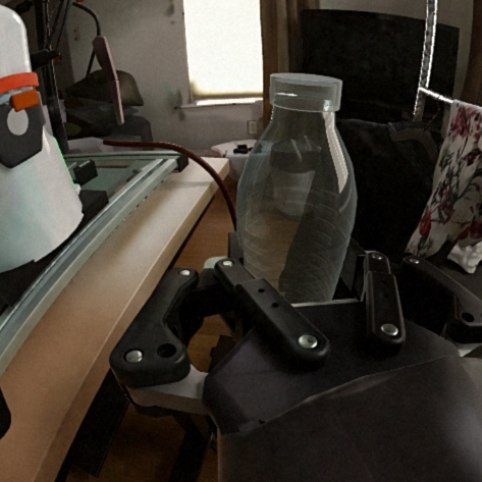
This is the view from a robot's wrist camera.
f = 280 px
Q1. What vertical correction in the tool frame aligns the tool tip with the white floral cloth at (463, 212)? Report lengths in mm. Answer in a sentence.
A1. It's 48 millimetres down.

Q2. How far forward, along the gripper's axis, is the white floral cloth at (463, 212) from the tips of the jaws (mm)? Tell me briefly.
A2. Roughly 207 millimetres.

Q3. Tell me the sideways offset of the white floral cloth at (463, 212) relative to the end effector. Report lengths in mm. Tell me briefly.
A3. About 370 millimetres right, I think.

